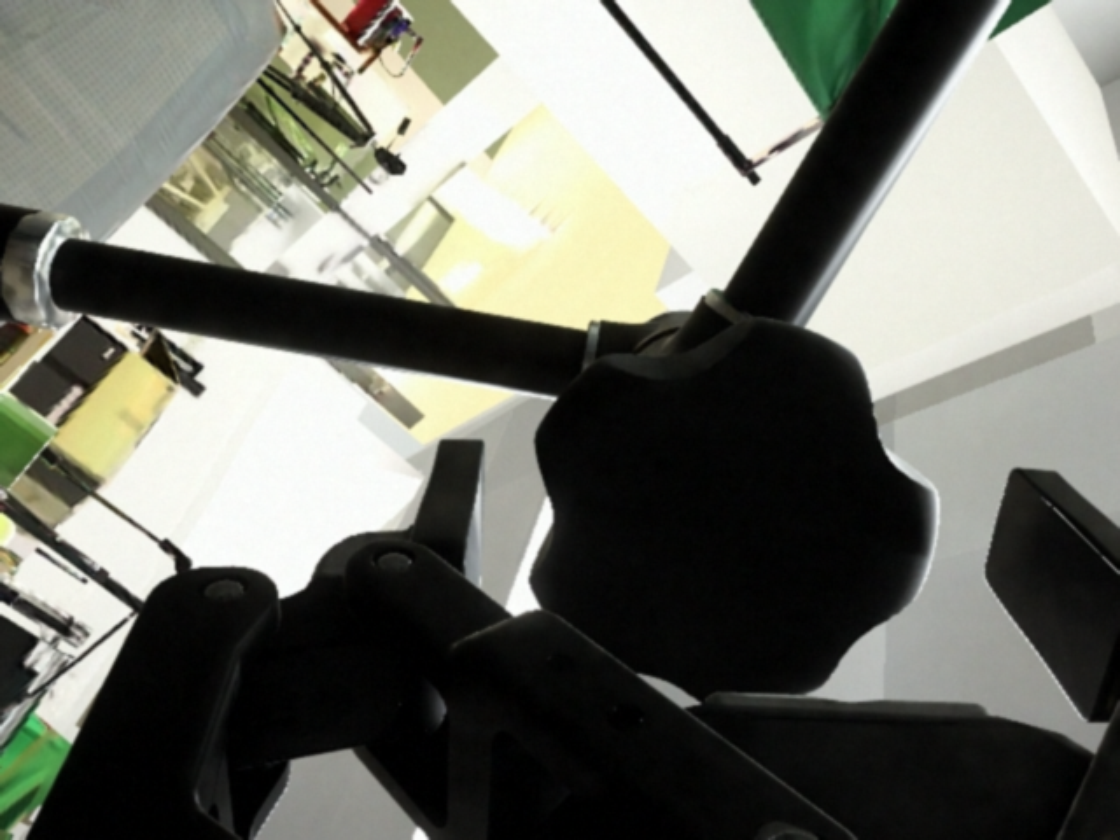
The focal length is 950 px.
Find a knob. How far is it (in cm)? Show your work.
Pixel: (741, 448)
Opposite edges: (551, 510), (937, 510)
Size in pixels = 937 - 551 = 386 px
Actual size ~ 6.5 cm
Depth = focal length * actual size / size in pixels = 950 * 6.5 / 386 = 16.0 cm
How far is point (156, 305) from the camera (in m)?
0.247
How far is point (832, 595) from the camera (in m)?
0.163
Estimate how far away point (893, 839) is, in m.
0.081
